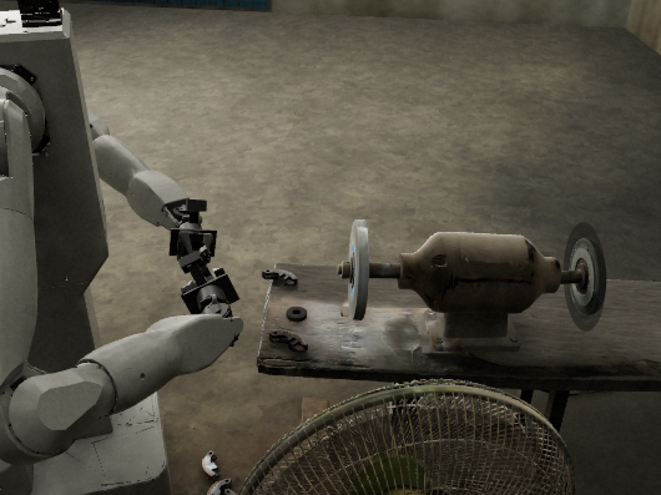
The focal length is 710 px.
How much extra distance from the camera does the surface at <362, 207> have compared with the surface at <10, 415>?
A. 0.6 meters B. 0.3 meters C. 1.1 meters D. 2.2 meters
D.
How much extra distance from the camera does the grey grinding wheel located at <580, 303> have compared with the surface at <127, 384>?
A. 0.4 meters B. 3.2 meters C. 1.7 meters D. 0.9 meters
A.
How much extra distance from the camera does the surface at <387, 259> have compared with the beige grinder motor located at <470, 277>?
A. 5.2 meters B. 10.2 meters C. 2.6 meters D. 1.3 meters
D.
